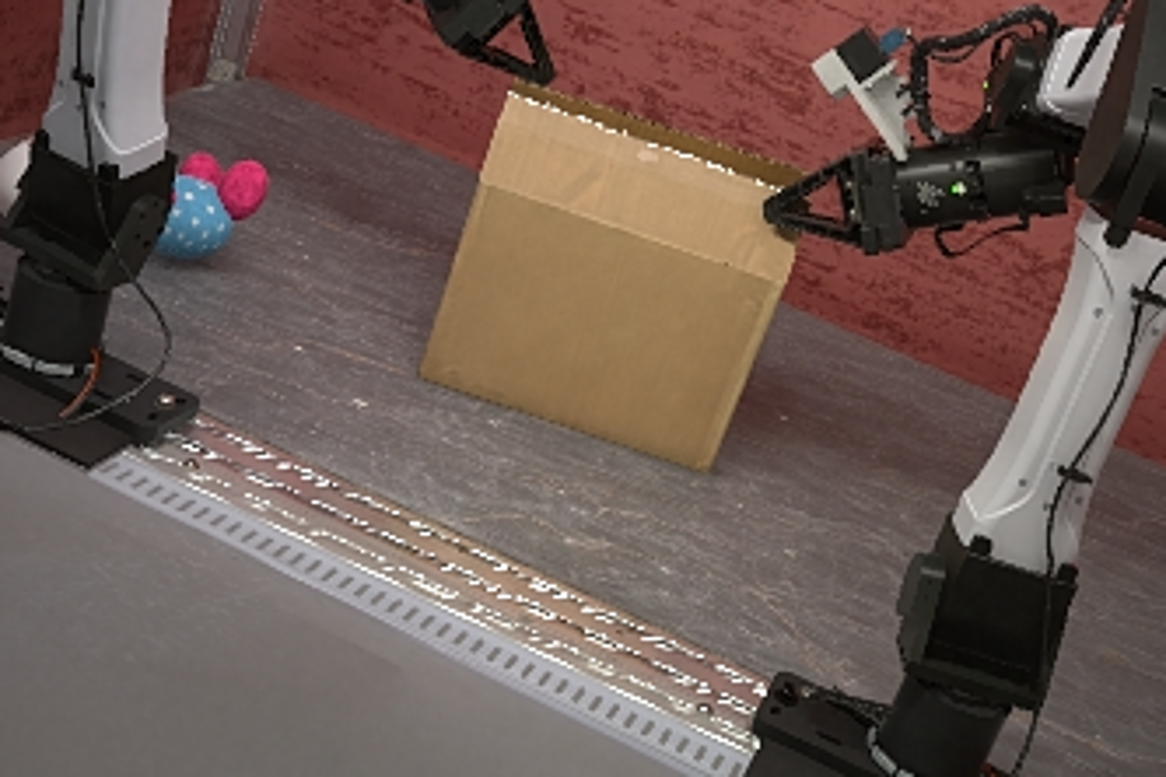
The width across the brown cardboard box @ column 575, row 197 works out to 0.23 m.
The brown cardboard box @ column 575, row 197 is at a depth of 1.34 m.
